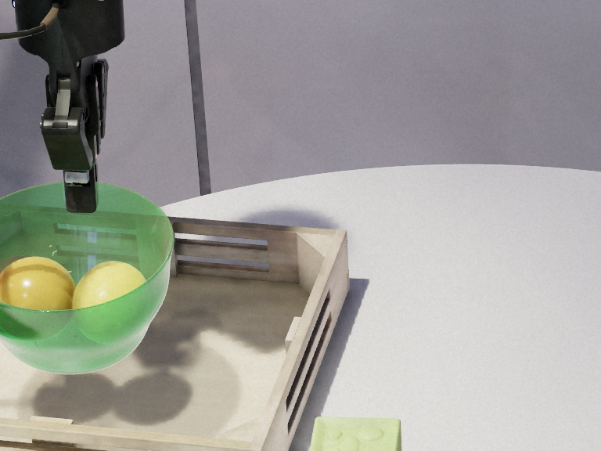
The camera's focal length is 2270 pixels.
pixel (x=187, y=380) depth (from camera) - 1.67m.
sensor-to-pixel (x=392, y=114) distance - 2.47m.
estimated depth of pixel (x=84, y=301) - 1.57m.
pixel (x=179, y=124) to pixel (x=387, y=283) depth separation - 0.76m.
